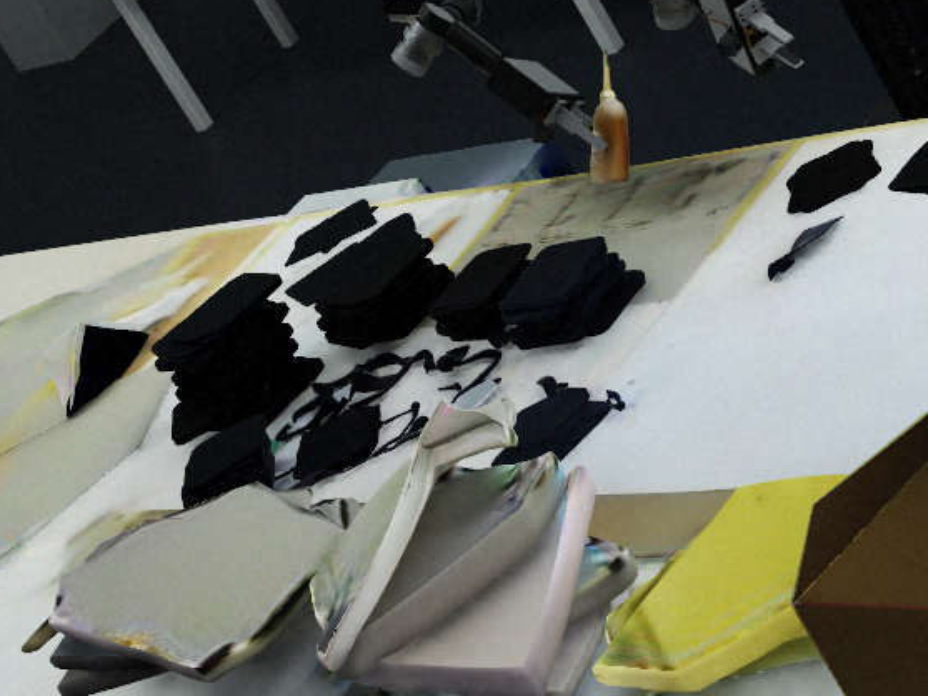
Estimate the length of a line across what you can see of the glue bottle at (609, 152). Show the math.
Real size ~ 11.1 cm
Edges: (609, 98), (609, 182)
Size in pixels = 182 - 98 = 84 px
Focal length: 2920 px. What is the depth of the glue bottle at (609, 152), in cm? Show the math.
Depth = focal length * real size / size in pixels = 2920 * 11.1 / 84 = 385.9 cm
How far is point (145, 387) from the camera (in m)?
4.341
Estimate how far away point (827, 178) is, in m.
3.701
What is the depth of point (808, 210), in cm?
365.8
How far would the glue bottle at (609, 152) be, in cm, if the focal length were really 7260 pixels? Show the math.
Depth = focal length * real size / size in pixels = 7260 * 11.1 / 84 = 959.4 cm
